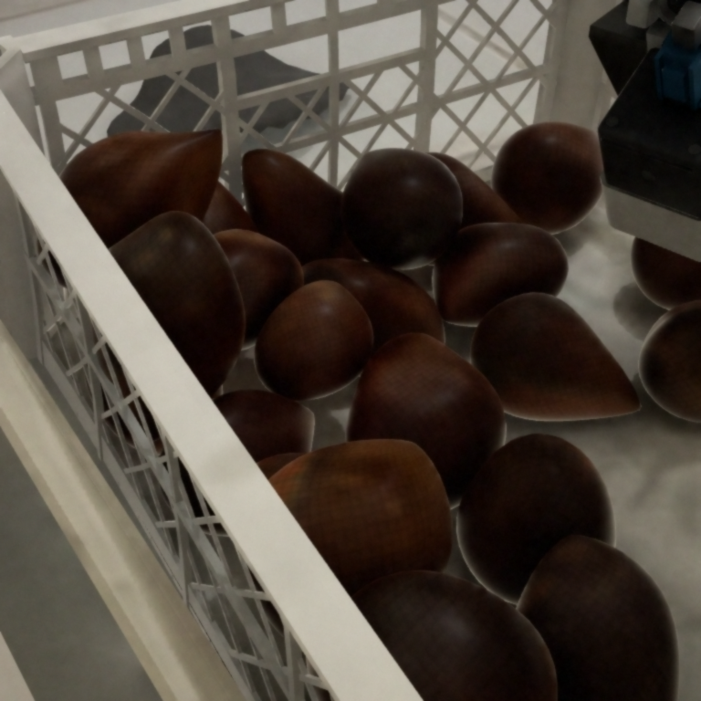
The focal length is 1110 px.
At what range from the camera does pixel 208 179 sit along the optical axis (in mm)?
416

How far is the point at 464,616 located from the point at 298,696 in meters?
0.05

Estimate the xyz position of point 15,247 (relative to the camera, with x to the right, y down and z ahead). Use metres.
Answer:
(-0.127, -0.039, 0.420)

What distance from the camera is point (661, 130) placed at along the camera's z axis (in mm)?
268

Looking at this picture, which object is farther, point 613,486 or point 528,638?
point 613,486

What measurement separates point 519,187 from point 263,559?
1.024 ft

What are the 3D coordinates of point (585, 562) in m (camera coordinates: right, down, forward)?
(0.066, 0.060, 0.312)

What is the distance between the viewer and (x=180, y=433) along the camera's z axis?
0.837 feet

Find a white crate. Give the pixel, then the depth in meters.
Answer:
(233, 618), 0.364 meters

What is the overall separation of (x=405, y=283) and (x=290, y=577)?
0.754ft

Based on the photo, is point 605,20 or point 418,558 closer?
point 418,558

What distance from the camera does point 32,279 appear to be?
16.83 inches

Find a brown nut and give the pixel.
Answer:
(522, 343)

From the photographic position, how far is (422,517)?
29.1cm

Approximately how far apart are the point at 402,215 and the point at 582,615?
184 mm

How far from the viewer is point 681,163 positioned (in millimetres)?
265

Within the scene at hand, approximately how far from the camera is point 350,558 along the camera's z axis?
28.3 cm

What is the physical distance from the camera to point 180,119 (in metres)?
0.57

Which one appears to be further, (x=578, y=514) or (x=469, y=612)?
(x=578, y=514)
